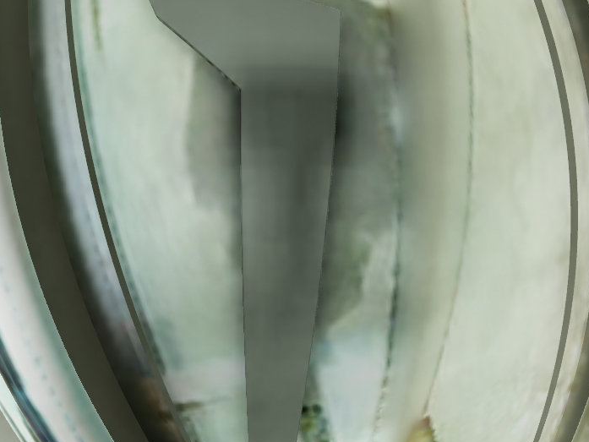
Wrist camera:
<question>How far away from the viewer does the point at (197, 129) sit?
1: 22 centimetres 2: 10 centimetres</question>
<answer>2</answer>
<question>The point at (108, 375) is how far from the camera?
1: 35 centimetres 2: 19 centimetres 3: 65 centimetres 4: 10 centimetres</question>
<answer>4</answer>
<question>In this picture, how far from the camera is the point at (334, 196)?
1: 17 centimetres 2: 25 centimetres 3: 11 centimetres</question>
<answer>3</answer>
